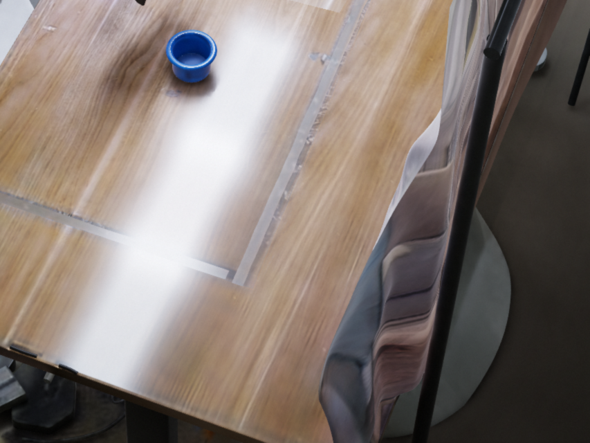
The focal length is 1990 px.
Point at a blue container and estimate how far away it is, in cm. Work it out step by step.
Position in the image: (187, 63)
Edges: (179, 79), (199, 31)
Size in the image = √((199 - 179)² + (79 - 31)²) = 52 px
Real size ≈ 8.0 cm
Depth = focal length × real size / size in the image = 1990 × 8.0 / 52 = 306.2 cm
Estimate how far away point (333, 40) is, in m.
3.11
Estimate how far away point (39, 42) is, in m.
3.10
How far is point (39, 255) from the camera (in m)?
2.87
